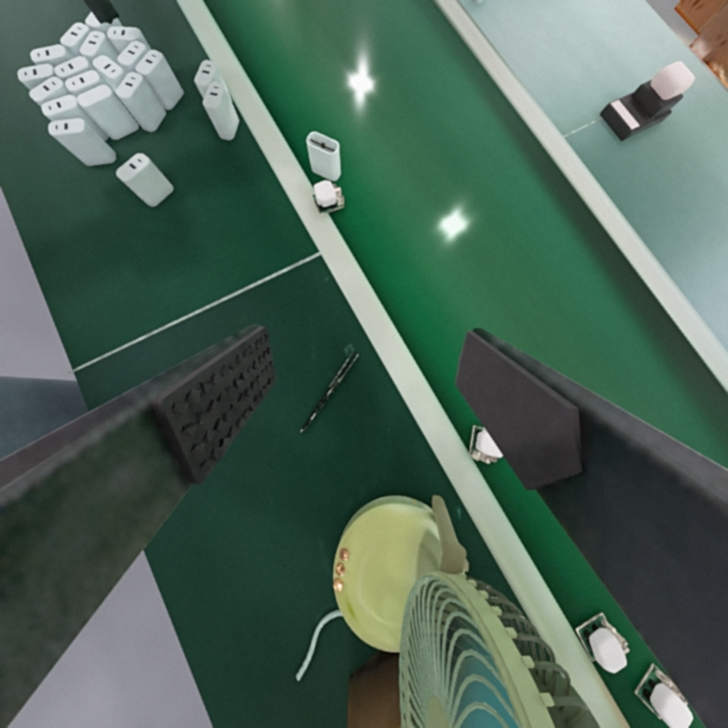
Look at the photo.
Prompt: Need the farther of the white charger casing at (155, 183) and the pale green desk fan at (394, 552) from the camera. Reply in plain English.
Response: The white charger casing, I'd say.

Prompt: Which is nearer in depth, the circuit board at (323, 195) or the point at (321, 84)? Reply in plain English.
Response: The circuit board at (323, 195), I think.

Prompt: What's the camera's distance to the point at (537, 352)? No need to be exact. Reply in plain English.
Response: Its depth is about 33 cm.

